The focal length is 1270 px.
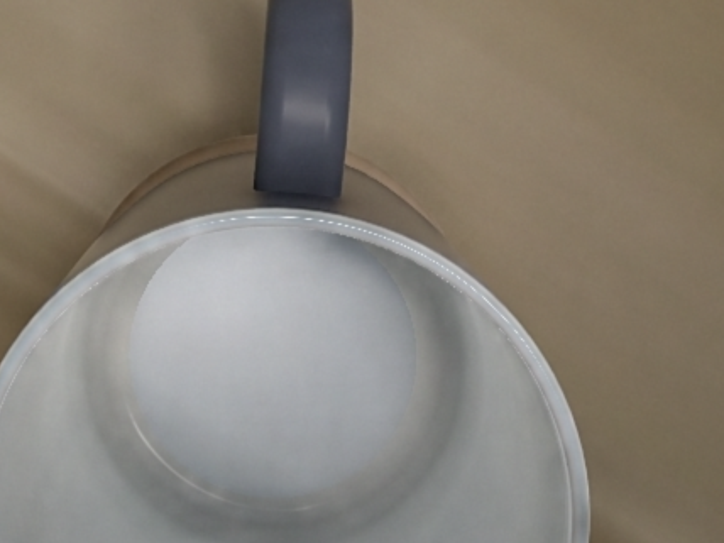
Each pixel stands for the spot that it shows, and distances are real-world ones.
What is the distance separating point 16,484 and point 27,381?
1.5 cm

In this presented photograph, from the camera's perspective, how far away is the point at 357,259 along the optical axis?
0.241m

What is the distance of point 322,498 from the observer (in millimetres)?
249

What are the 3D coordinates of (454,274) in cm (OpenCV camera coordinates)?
(1.1, 0.0, 15.6)

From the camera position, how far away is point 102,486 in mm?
230

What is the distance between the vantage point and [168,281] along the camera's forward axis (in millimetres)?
238

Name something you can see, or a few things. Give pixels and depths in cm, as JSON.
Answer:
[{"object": "cup", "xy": [219, 386], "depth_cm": 24.3}]

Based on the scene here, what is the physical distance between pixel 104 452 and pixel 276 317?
1.62 inches

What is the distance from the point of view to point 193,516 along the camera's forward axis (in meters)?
0.245

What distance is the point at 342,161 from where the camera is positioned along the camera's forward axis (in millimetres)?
169

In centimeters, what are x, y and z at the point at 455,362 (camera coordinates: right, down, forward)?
(1.7, 1.7, 24.2)

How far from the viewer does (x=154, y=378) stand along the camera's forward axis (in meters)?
0.242

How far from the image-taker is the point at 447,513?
227 mm
